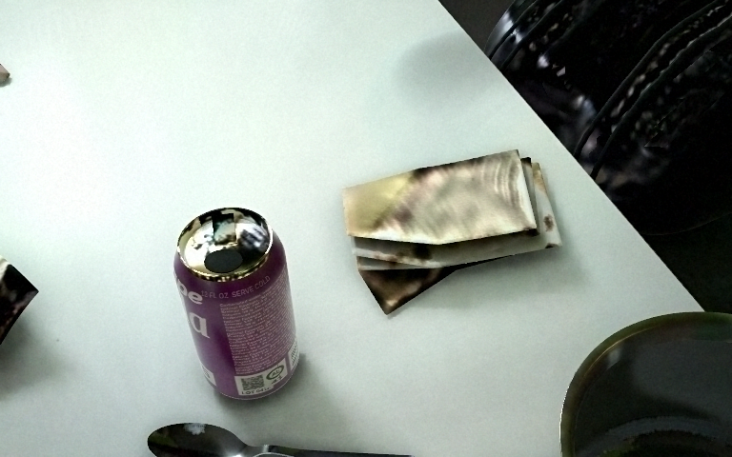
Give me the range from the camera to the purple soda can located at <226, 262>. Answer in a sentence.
That's 465 mm.

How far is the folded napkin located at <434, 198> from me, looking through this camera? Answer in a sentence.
The folded napkin located at <434, 198> sits about 643 mm away.

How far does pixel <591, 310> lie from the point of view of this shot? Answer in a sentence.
It's roughly 582 mm from the lens.

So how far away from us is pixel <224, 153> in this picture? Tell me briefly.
Estimated at 714 mm.

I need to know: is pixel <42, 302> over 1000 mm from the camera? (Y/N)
N

